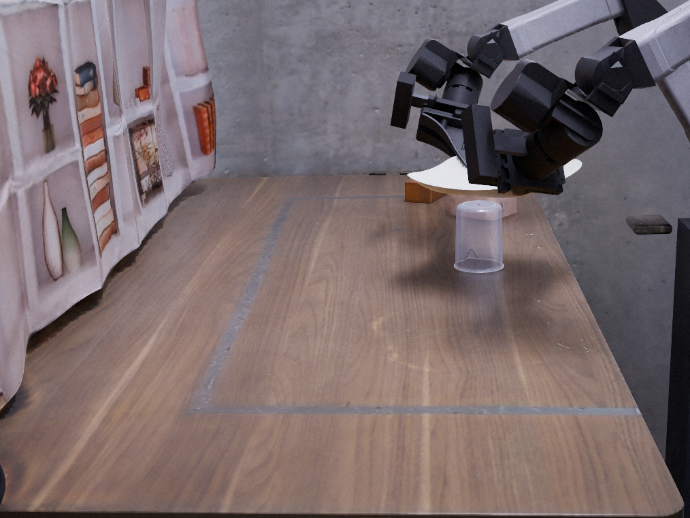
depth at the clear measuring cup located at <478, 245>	158 centimeters.
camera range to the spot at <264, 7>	227 centimeters.
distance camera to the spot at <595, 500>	92 centimeters.
